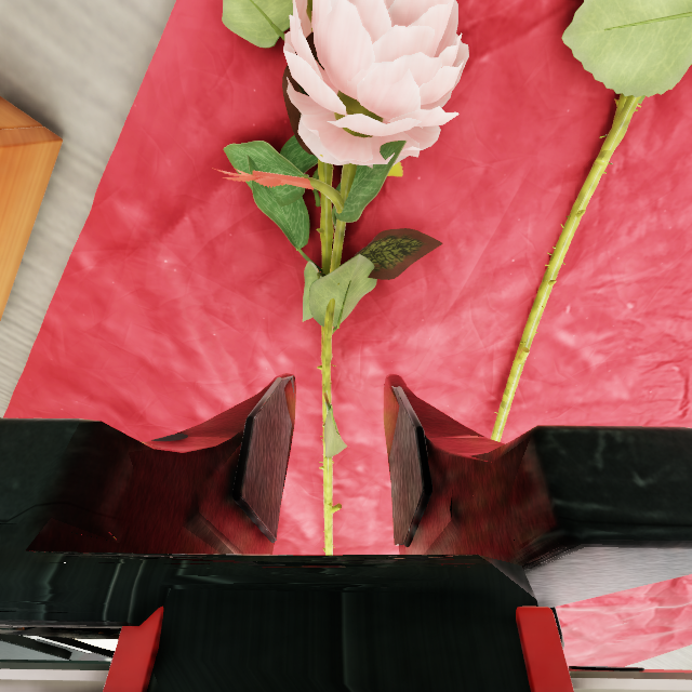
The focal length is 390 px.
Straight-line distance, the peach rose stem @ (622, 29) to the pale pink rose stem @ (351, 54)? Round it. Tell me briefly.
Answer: approx 3 in
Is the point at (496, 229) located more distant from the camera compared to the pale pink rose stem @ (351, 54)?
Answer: Yes.
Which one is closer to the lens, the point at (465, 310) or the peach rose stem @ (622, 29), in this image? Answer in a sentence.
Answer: The peach rose stem @ (622, 29) sits closer.
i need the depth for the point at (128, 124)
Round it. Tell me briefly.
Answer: Approximately 5 in.
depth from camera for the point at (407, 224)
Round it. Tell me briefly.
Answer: 6 in, roughly.
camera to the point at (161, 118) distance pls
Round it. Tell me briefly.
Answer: Estimated at 5 in.
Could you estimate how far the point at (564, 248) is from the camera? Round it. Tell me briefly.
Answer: 6 in or so.
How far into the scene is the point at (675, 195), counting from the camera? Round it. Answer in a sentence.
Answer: It's roughly 5 in from the lens.
